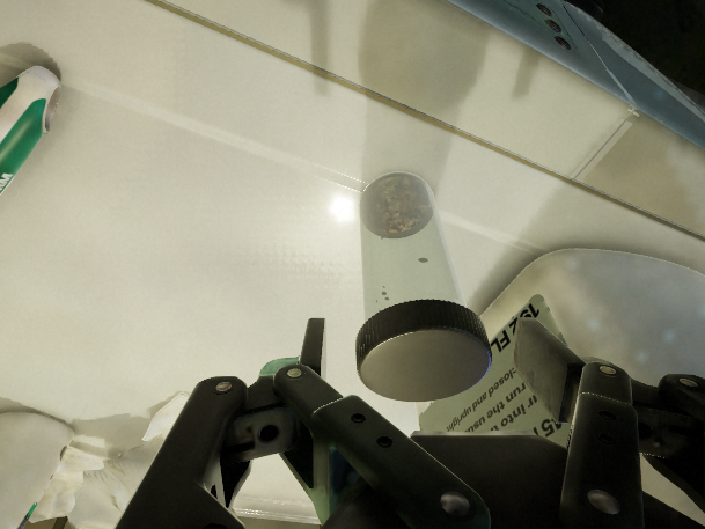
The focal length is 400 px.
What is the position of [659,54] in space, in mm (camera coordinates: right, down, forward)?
(851, -581, 1117)

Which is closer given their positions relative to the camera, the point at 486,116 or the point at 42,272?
the point at 486,116

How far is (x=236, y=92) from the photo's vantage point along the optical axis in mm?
179

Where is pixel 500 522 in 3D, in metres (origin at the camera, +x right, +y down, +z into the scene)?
(0.026, 0.046, 0.071)

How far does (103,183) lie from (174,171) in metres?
0.040

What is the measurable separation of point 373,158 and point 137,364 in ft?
0.868

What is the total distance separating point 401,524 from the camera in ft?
0.230

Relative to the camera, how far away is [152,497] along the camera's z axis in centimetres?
7.2

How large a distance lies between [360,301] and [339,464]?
190 mm

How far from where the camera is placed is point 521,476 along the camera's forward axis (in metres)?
0.081

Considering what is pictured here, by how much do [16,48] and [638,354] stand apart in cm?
30.5

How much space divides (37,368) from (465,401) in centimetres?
34.7

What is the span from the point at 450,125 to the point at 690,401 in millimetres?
141

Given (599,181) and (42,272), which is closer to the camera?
(599,181)

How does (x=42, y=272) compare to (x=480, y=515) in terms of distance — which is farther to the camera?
(x=42, y=272)

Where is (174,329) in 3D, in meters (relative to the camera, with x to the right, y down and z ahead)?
(-0.134, 0.049, 0.298)

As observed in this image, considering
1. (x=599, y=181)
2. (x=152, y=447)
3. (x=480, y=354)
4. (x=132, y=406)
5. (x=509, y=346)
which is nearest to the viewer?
(x=480, y=354)

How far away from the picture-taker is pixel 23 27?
0.528 feet

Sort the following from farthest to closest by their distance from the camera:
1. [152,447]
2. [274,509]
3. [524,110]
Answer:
[274,509] → [152,447] → [524,110]

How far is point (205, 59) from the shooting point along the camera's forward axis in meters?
0.170

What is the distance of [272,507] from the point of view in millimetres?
572

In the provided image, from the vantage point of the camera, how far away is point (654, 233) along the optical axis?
0.238 meters

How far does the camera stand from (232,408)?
0.098 metres
